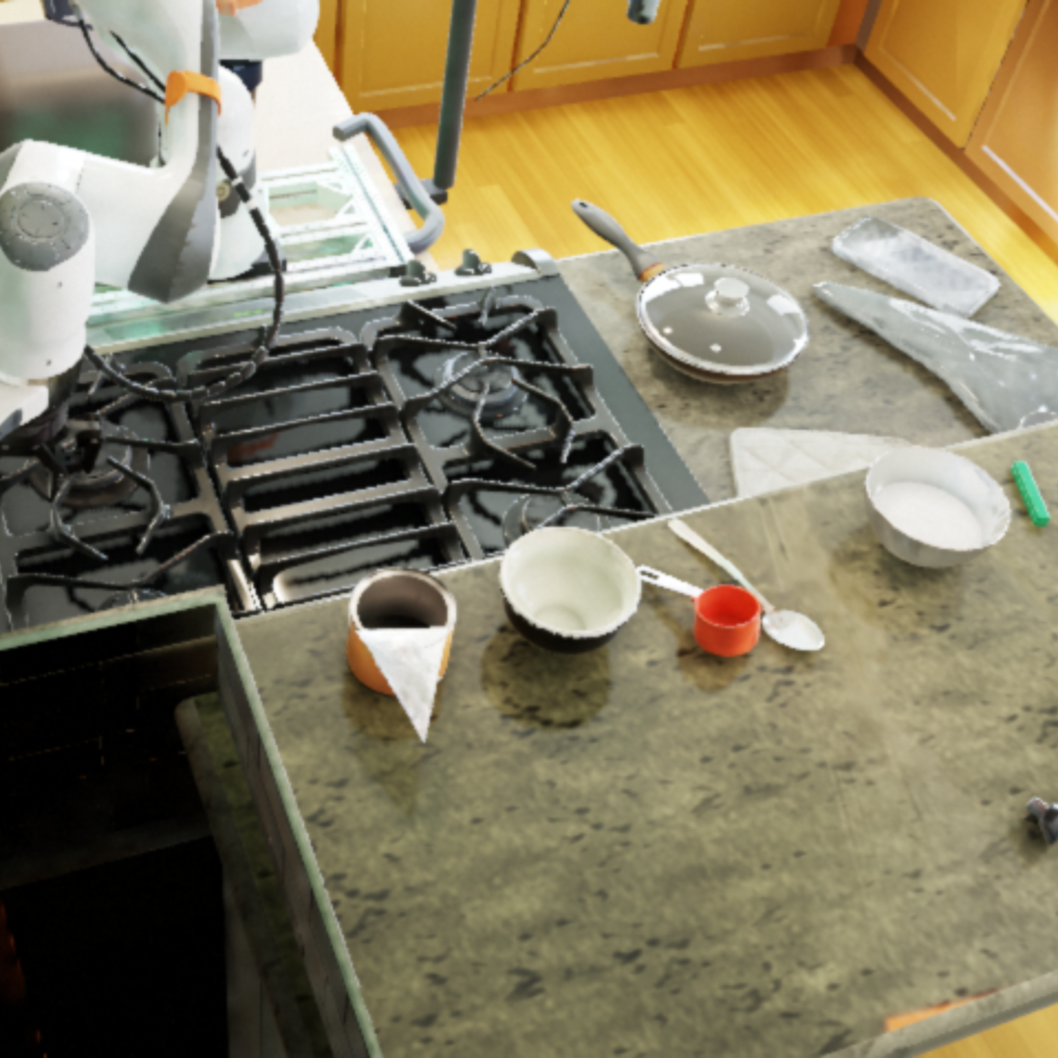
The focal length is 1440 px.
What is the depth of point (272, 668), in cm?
115.4
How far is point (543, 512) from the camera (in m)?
1.476
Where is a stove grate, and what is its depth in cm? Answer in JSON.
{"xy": [289, 468], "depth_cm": 146.0}
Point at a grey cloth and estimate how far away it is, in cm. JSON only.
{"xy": [977, 360], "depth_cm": 168.6}
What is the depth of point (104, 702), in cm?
109.9
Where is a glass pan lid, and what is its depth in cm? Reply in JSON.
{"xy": [757, 327], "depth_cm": 164.5}
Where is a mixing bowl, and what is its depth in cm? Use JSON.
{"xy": [915, 492], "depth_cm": 128.6}
